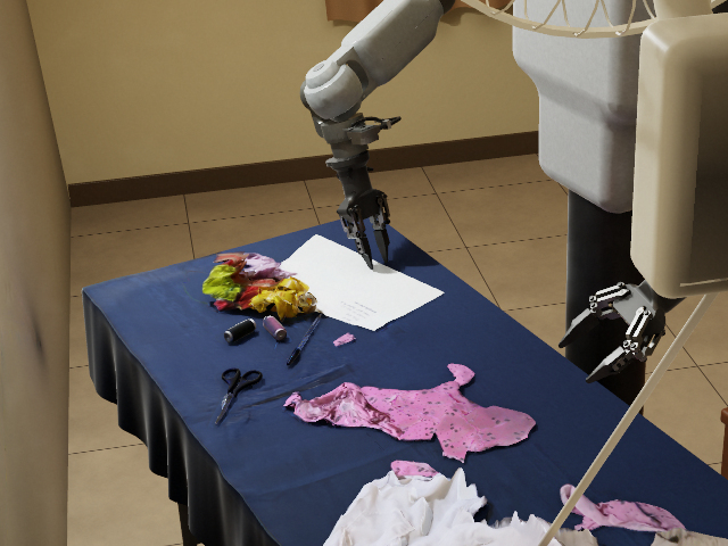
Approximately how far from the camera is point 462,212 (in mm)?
4393

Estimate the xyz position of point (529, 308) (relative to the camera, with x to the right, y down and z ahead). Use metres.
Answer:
(0.452, 0.098, 3.829)

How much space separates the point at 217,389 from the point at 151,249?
220.3 centimetres

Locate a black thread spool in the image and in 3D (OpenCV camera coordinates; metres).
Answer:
(248, 328), at (-0.185, 0.088, 2.243)

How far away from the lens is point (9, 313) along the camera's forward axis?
2749mm

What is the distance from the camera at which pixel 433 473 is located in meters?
1.895

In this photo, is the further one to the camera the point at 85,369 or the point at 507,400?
the point at 85,369

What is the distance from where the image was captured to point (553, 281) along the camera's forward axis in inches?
155.94

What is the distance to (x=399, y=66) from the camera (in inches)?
94.21

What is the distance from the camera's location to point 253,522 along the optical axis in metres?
1.838

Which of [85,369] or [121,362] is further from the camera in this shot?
[85,369]

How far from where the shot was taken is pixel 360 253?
95.23 inches

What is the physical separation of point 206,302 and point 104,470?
1.037 meters

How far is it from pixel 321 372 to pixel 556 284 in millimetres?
1902

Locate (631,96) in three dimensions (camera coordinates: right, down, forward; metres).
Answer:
(0.361, -0.238, 1.886)

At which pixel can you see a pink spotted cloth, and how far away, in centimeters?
(423, 416), 201.2 centimeters

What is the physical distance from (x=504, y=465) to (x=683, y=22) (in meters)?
1.110

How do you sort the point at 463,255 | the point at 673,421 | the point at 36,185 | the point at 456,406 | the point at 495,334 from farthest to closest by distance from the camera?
the point at 463,255, the point at 36,185, the point at 673,421, the point at 495,334, the point at 456,406

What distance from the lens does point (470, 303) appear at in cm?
231.4
